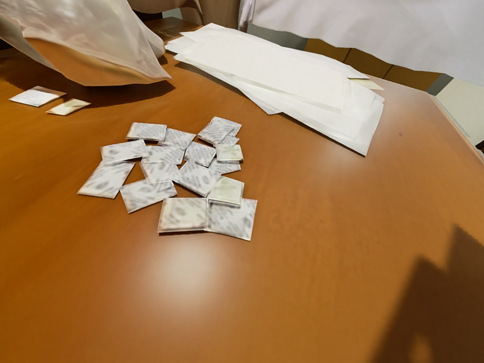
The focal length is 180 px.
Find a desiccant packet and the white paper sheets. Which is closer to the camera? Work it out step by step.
Desiccant packet: at (100, 182), depth ≈ 15.1 cm
White paper sheets: at (238, 52), depth ≈ 36.4 cm
Comparison: 15.1 < 36.4
Closer to the camera: desiccant packet
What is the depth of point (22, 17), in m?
0.17
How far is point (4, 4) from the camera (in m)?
0.17
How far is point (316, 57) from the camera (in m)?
0.50
